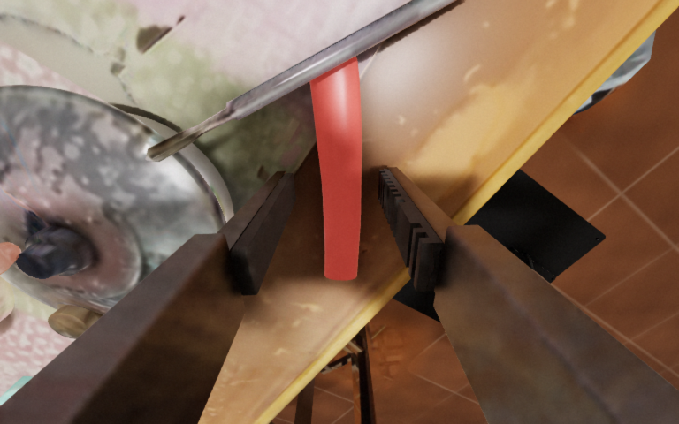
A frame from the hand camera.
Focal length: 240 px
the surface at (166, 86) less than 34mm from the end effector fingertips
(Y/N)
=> N
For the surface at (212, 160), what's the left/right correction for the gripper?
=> Centering the tool tip on the surface at (212, 160) calls for a sideways translation of 52mm to the left.
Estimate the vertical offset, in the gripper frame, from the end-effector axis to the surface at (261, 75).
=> In the eye-in-hand camera, the up/down gap between the gripper's aim and the surface at (261, 75) is 39mm up.
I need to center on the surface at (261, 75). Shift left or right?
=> To center on the surface at (261, 75), the arm must translate left.
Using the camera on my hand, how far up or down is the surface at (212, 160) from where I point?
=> In the wrist view, the vertical jog that puts the tool tip in line with the surface at (212, 160) is 8mm up.
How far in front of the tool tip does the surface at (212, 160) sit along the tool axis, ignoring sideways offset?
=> Along where the gripper points, the separation between its tips and the surface at (212, 160) is 8mm.
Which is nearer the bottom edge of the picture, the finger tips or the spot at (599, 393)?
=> The spot at (599, 393) is closer to the bottom edge than the finger tips.
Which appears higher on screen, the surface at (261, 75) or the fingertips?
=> The surface at (261, 75) is higher in the camera image.
